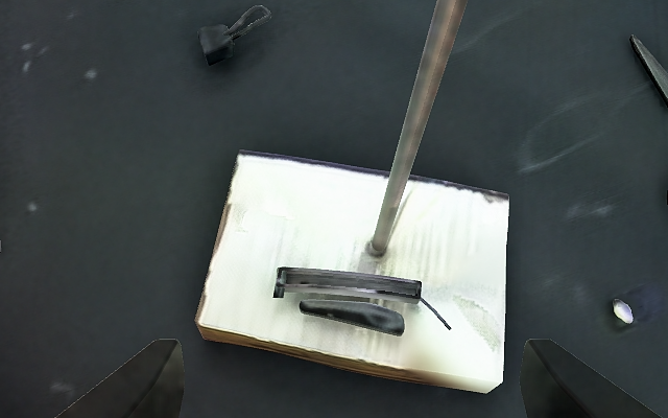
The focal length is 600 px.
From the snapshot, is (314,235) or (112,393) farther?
(314,235)

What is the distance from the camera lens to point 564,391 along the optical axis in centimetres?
8.7

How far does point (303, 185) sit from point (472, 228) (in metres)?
0.062

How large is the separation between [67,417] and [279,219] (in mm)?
134

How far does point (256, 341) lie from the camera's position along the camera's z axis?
0.647ft

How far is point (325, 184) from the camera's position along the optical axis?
21.7cm

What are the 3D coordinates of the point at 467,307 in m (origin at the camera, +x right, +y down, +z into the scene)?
(0.044, 0.032, 0.196)

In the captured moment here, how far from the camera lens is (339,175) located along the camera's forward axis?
219mm

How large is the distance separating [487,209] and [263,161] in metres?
0.083

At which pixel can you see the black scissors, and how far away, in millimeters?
[653, 73], 258 millimeters

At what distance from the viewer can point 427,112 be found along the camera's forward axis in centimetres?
12.8

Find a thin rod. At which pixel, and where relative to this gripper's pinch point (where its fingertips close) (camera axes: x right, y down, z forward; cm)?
(449, 28), offset (1.7, -5.9, -0.3)

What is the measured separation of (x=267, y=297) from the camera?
19.7 centimetres

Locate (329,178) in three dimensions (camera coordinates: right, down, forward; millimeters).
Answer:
(-2, -11, 218)

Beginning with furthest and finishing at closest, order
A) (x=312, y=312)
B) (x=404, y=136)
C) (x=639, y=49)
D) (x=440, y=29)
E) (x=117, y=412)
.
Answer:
(x=639, y=49)
(x=312, y=312)
(x=404, y=136)
(x=440, y=29)
(x=117, y=412)

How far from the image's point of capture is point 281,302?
0.196 metres

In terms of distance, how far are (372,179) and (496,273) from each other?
55mm

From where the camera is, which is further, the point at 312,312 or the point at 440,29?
the point at 312,312

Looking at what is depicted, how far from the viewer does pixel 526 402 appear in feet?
0.339
